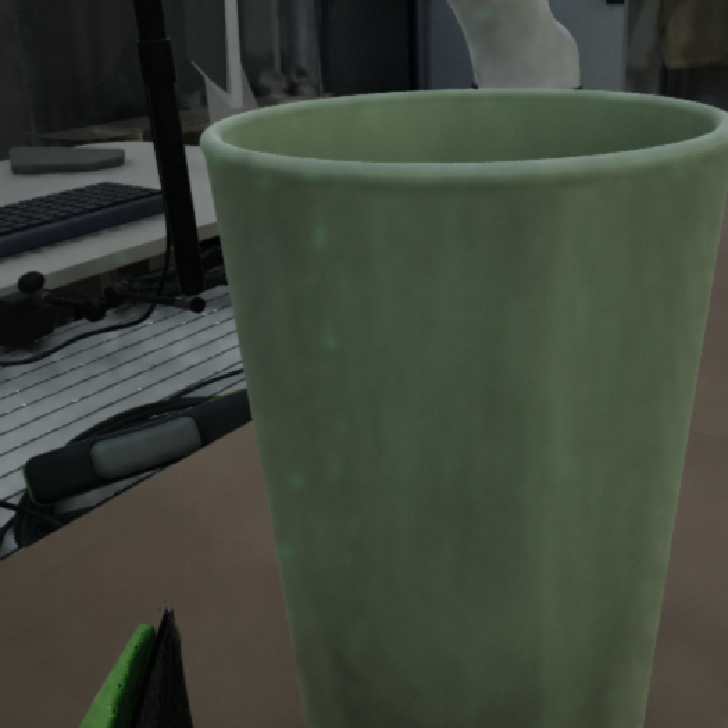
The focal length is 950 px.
Q: If I'm looking through this camera, how far away is the light green cup located at (546, 436), in centimetres?
A: 13.6 cm
Q: between the spot at (573, 593) and the spot at (203, 417) which is further from camera
A: The spot at (203, 417)
Q: Compared to the spot at (373, 195), how much farther from the lens is the spot at (359, 714), in centimetres?
A: 4.7 cm
Q: Which is further into the scene, the spot at (388, 357) or the spot at (335, 623)?
A: The spot at (335, 623)
Q: Camera distance of the spot at (632, 691), in centimetres?
A: 17.2 cm
